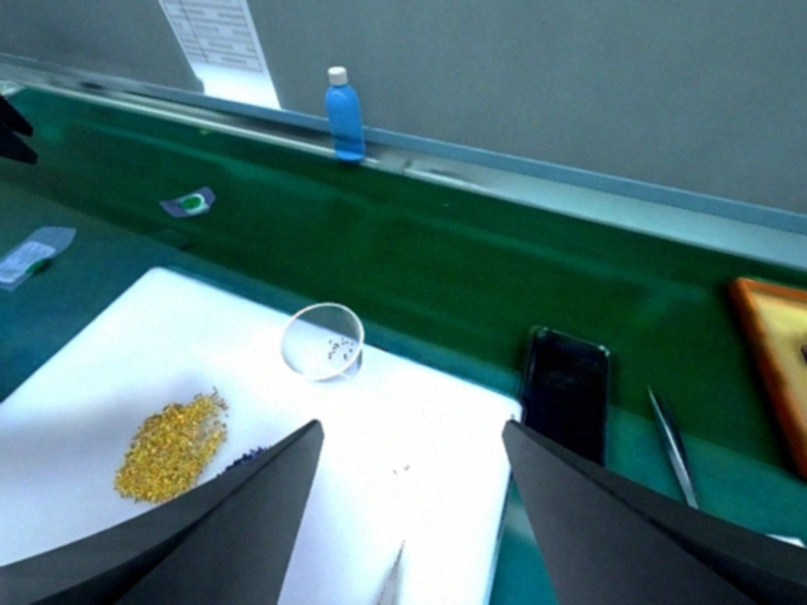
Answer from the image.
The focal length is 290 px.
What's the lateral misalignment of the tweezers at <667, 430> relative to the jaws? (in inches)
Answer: 9.2in right.
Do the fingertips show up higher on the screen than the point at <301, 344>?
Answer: No.
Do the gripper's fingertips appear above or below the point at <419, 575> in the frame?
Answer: Above.
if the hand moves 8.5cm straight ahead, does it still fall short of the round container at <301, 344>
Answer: Yes.
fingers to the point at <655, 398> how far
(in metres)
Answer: 0.299m.
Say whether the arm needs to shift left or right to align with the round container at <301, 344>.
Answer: Left.
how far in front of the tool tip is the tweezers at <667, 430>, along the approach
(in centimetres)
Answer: 7.7cm.
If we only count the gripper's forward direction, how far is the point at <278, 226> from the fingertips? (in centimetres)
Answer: 35.2cm.
